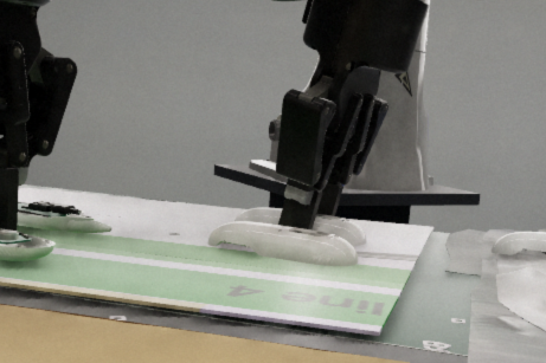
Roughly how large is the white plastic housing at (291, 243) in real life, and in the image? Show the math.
Real span ≈ 9.4 cm
Edges: (212, 231), (356, 253)
Span in the image = √((356 − 212)² + (253 − 231)²) = 146 px
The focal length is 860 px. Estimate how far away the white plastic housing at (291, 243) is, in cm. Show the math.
Depth = focal length × real span ÷ span in the image = 860 × 9.4 ÷ 146 = 55.4 cm
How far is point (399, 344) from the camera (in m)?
0.377
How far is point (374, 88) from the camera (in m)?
0.602
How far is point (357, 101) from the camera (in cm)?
56.0
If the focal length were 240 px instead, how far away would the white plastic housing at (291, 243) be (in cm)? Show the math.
Depth = focal length × real span ÷ span in the image = 240 × 9.4 ÷ 146 = 15.5 cm
